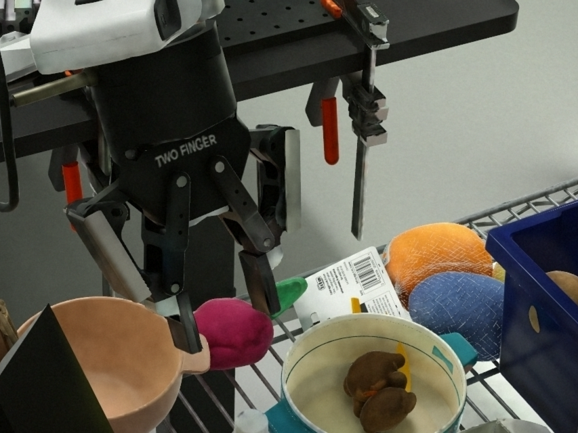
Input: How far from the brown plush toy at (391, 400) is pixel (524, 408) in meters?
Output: 1.10m.
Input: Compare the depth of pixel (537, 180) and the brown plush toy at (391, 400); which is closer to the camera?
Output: The brown plush toy at (391, 400).
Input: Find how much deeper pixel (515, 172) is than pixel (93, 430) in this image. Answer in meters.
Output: 1.82m.
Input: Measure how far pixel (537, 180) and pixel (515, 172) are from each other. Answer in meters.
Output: 0.04m.
